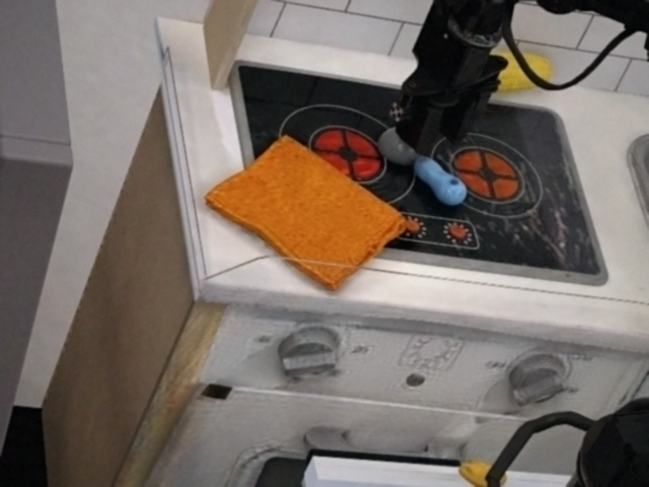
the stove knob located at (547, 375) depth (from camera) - 1.9 meters
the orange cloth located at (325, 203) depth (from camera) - 1.8 meters
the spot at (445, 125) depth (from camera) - 1.9 meters
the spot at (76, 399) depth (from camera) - 2.1 meters
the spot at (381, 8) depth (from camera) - 2.0 meters
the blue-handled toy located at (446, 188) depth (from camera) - 1.9 meters
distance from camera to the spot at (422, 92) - 1.8 meters
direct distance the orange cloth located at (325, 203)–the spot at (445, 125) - 0.1 meters
